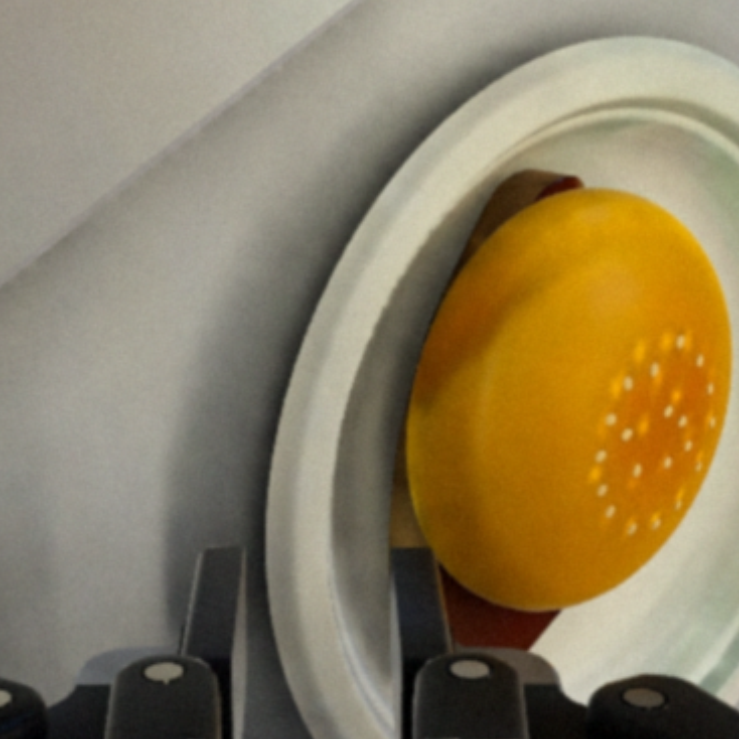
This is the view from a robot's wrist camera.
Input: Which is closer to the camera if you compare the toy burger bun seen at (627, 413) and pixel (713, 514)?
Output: Going with the toy burger bun seen at (627, 413).
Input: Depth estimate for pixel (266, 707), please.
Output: Close to 257mm.
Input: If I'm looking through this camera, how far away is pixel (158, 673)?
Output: 165mm.
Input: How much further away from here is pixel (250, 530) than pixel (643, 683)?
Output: Pixel (250, 530) is farther by 82mm.
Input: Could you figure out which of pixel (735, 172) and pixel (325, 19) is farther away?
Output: Pixel (735, 172), I'd say.
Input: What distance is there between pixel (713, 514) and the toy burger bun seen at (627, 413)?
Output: Somewhere around 83mm.
